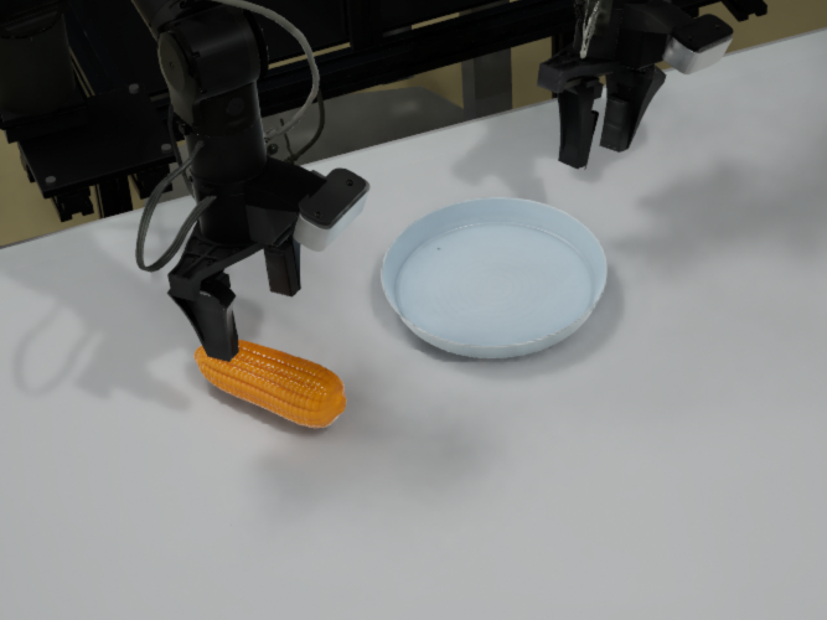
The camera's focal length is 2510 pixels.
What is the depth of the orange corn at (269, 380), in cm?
191.4
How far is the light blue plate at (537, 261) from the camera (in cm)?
197.9
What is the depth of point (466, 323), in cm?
196.7
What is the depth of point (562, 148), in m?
1.990
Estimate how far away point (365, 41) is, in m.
2.344
